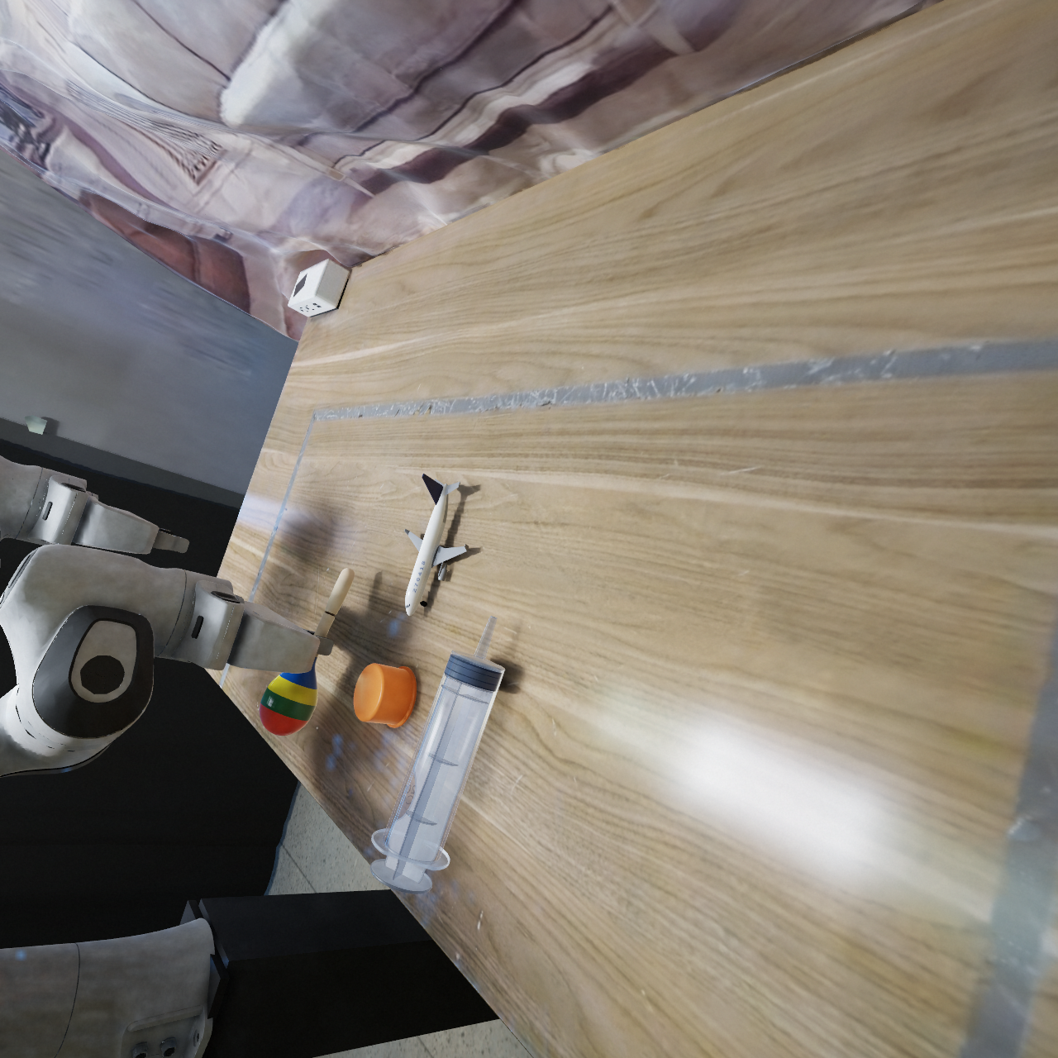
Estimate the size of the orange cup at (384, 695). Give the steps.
True size: about 5.5 cm
Edges: (379, 723), (391, 666)
Size in pixels = sqrt((391 - 379)^2 + (723 - 666)^2) = 58 px
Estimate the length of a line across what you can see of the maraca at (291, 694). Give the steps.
True size: about 5.6 cm
Edges: (263, 694), (317, 695)
Size in pixels = sqrt((317 - 263)^2 + (695 - 694)^2) = 54 px
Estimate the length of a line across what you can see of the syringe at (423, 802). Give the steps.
True size: about 19.1 cm
Edges: (398, 890), (467, 653)
Size in pixels = sqrt((467 - 398)^2 + (890 - 653)^2) = 247 px
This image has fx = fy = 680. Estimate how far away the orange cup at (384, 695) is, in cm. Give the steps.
Depth = focal length * true size / size in pixels = 680 * 5.5 / 58 = 64.5 cm
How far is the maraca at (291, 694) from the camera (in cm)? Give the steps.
Depth = focal length * true size / size in pixels = 680 * 5.6 / 54 = 70.5 cm
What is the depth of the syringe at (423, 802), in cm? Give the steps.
Depth = focal length * true size / size in pixels = 680 * 19.1 / 247 = 52.6 cm
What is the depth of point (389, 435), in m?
0.887
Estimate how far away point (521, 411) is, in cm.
67.6
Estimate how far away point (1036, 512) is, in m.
0.327
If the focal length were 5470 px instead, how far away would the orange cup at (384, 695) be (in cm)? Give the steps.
Depth = focal length * true size / size in pixels = 5470 * 5.5 / 58 = 518.7 cm
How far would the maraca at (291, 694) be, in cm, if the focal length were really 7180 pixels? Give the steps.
Depth = focal length * true size / size in pixels = 7180 * 5.6 / 54 = 744.6 cm
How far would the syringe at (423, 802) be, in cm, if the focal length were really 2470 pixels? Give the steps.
Depth = focal length * true size / size in pixels = 2470 * 19.1 / 247 = 191.0 cm
